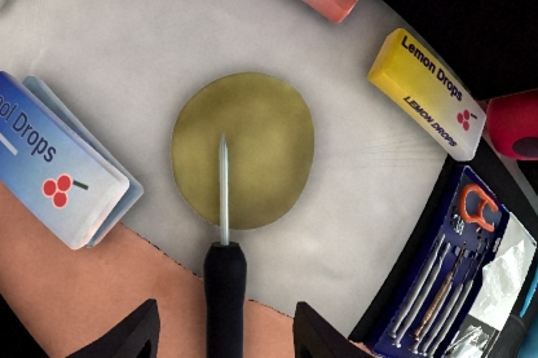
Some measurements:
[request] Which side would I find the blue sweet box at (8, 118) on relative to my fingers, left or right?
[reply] Left
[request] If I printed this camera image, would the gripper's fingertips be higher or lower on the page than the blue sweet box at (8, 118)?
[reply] Lower
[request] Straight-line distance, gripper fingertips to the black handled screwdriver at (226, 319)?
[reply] About 31 mm
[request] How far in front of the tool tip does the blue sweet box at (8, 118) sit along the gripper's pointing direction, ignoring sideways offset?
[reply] About 31 mm
